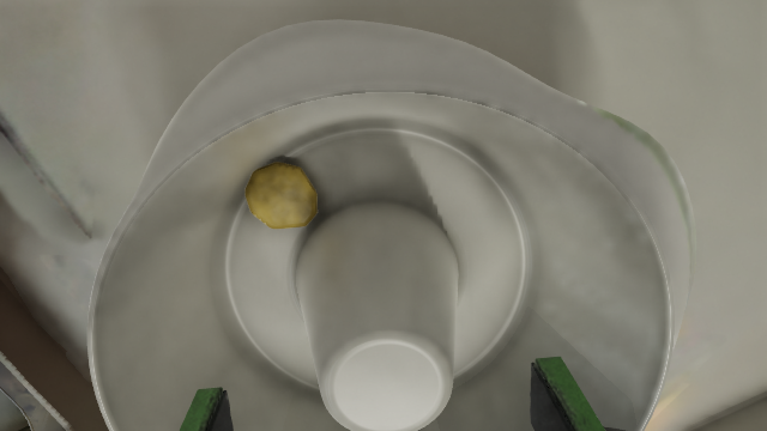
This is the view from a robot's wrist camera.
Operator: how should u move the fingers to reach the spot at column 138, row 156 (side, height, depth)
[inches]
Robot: left by 4.3; up by 1.9; forward by 4.2
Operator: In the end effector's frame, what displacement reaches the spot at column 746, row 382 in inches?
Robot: right by 9.0; down by 3.8; forward by 4.2
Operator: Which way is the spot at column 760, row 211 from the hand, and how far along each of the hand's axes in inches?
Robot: right by 8.2; up by 0.6; forward by 4.2
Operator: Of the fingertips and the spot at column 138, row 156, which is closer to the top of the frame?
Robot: the spot at column 138, row 156
